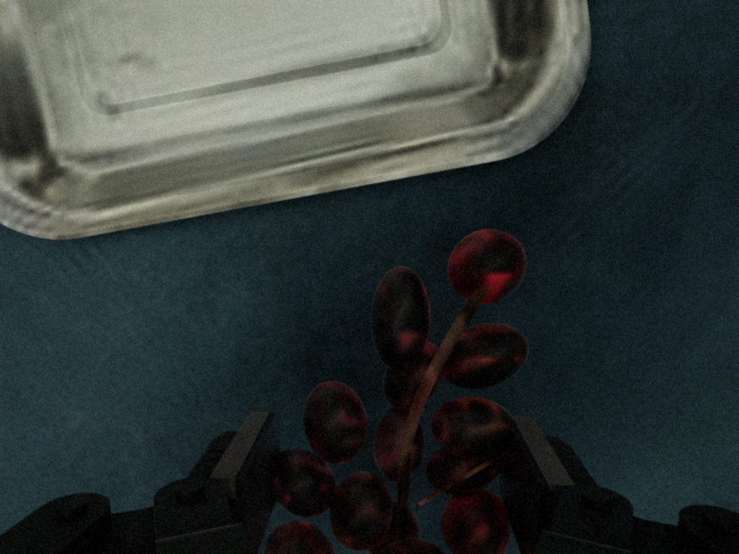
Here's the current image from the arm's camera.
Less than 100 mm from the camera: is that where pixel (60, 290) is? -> No
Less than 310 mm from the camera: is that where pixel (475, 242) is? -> Yes
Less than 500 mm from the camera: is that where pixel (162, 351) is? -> Yes
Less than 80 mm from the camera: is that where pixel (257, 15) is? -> No
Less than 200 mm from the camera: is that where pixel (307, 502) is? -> Yes
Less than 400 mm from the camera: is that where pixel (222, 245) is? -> Yes
